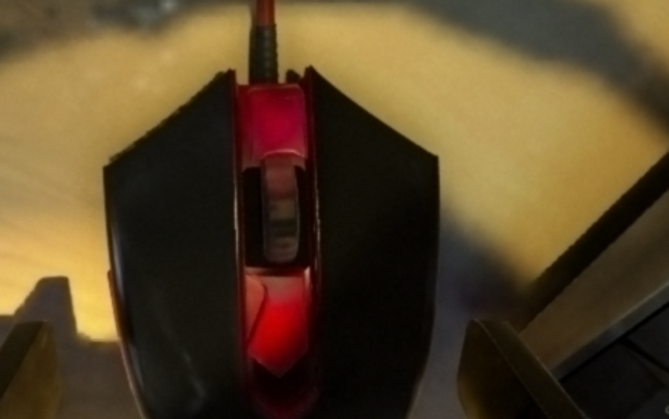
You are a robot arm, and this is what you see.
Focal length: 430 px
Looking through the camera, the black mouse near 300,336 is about 8.1 cm away.
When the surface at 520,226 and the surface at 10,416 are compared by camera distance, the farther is the surface at 520,226.
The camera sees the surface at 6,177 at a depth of 8.6 cm.
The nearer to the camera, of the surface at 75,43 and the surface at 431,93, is the surface at 75,43.
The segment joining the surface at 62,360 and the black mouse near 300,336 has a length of 8.2 cm.
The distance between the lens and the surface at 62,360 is 11.5 cm.
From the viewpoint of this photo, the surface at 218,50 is 8.5 cm away.
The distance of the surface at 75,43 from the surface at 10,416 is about 7.1 cm.
